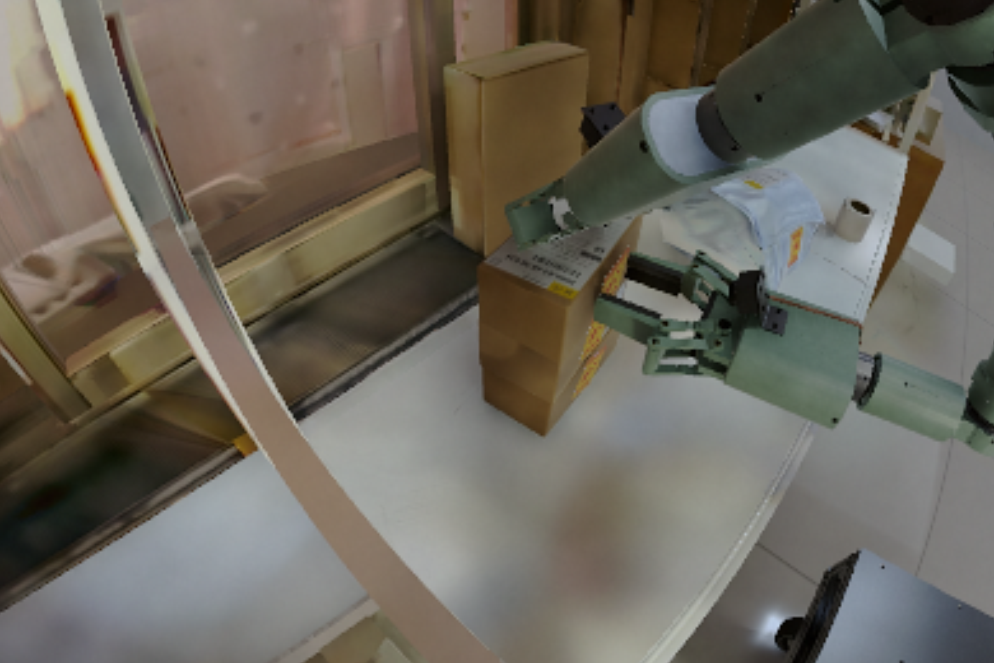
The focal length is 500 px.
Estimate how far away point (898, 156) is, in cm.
96.7
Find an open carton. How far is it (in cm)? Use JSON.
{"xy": [730, 6], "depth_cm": 86.9}
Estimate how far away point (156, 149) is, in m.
0.227
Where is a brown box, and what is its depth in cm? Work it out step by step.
Location: (523, 360)
Edge pixels: (479, 361), (583, 363)
Size in the image = sqrt((583 - 479)^2 + (363 - 361)^2) = 104 px
Physical size ≈ 9.3 cm
Distance = focal length * physical size / size in the image = 500 * 9.3 / 104 = 44.7 cm
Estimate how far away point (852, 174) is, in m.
0.875
